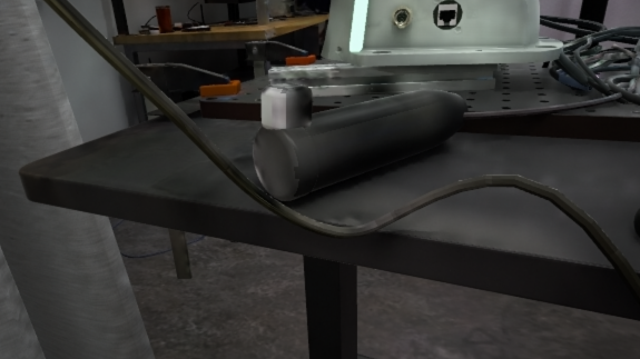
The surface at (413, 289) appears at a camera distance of 144.7 centimeters.
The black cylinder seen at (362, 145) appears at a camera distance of 22.3 centimeters.
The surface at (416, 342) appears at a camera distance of 122.0 centimeters.
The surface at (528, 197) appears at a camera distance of 21.5 centimeters.
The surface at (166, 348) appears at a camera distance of 119.1 centimeters.
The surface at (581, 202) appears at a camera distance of 20.8 centimeters.
